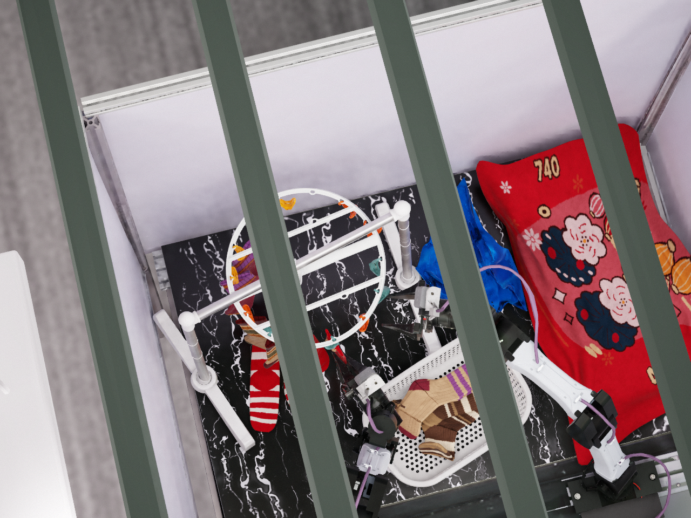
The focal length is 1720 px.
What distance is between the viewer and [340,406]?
387.6 cm

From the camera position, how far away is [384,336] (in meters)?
3.92

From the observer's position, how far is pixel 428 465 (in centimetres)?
383.6

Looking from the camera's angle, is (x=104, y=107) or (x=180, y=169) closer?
(x=104, y=107)

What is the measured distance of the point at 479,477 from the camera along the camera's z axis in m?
3.83

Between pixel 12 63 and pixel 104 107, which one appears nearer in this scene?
pixel 104 107

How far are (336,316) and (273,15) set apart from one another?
132.8 centimetres

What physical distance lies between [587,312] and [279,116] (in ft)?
2.91

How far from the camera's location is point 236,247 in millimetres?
3531

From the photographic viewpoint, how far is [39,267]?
186.89 inches

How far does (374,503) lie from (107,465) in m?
1.40

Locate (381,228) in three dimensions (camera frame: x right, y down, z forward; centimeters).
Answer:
(7.3, -6.2, 348.6)

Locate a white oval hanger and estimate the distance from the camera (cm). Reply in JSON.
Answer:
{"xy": [326, 261], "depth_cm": 346.2}

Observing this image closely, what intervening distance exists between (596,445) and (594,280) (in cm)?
44.8

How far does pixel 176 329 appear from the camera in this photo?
12.787 ft

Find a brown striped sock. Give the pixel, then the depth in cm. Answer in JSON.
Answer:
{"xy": [445, 440], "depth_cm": 381.2}

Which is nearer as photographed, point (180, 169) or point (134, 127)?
point (134, 127)

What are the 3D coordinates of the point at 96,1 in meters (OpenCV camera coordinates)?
(-0.719, -0.743, 4.960)

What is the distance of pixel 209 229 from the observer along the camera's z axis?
3.96 meters
